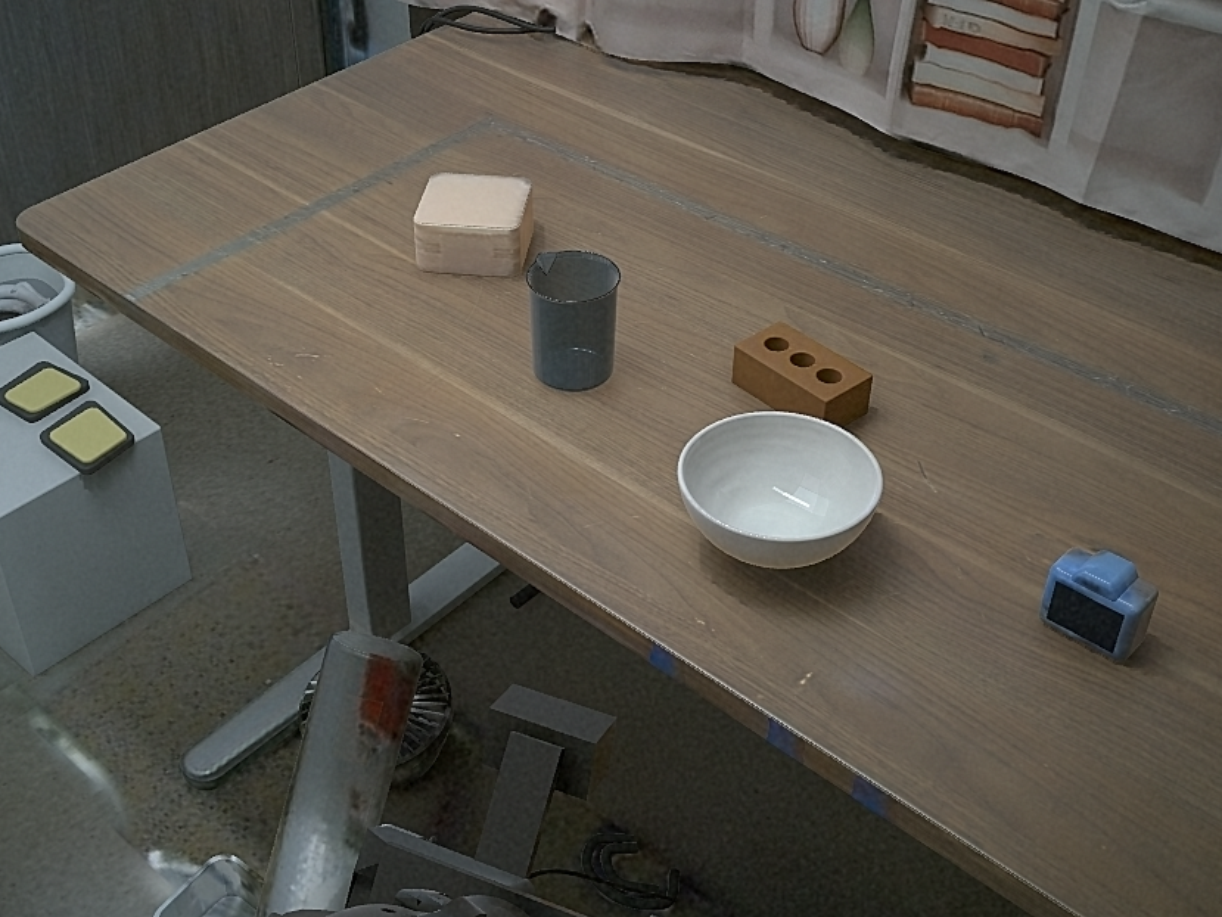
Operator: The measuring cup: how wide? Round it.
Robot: 7 centimetres
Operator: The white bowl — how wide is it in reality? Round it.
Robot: 14 centimetres
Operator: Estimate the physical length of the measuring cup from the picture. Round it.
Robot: 12 centimetres
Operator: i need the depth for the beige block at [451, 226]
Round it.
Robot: 143 centimetres
